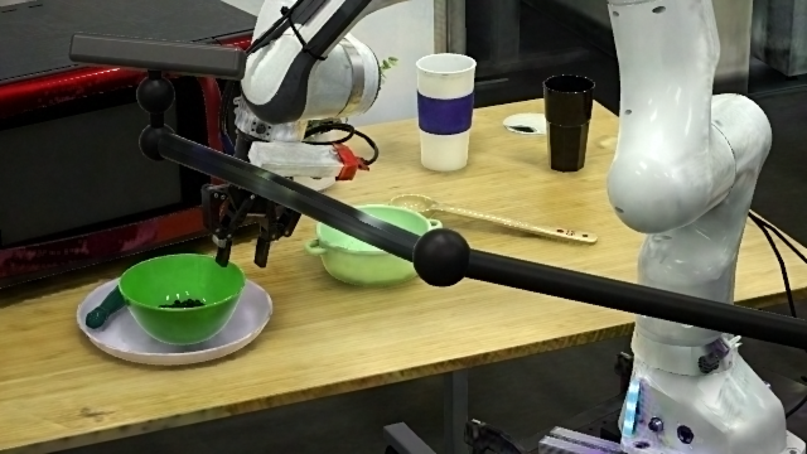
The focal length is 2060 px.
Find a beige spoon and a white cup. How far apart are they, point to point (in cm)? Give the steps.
Beige spoon: at (428, 204), depth ≈ 292.5 cm
White cup: at (455, 105), depth ≈ 302.4 cm
Gap across the image ≈ 15.3 cm
Depth gap = 302.4 − 292.5 = 9.9 cm
Distance = √(gap across the image² + depth gap²) = √(15.3² + 9.9²) = 18.2 cm
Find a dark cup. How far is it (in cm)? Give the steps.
Location: (565, 153)
Edges: (569, 74), (569, 171)
Span in the image = 171 − 74 = 97 px
True span ≈ 14.4 cm
Distance from the camera = focal length × true span / span in the image = 2060 × 14.4 / 97 = 305.8 cm
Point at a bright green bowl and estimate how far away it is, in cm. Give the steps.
Location: (225, 290)
Edges: (123, 298), (239, 298)
Span in the image = 239 − 123 = 116 px
True span ≈ 14.1 cm
Distance from the camera = focal length × true span / span in the image = 2060 × 14.1 / 116 = 250.4 cm
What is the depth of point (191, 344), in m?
2.567
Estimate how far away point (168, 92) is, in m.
1.997
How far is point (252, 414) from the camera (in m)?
4.075
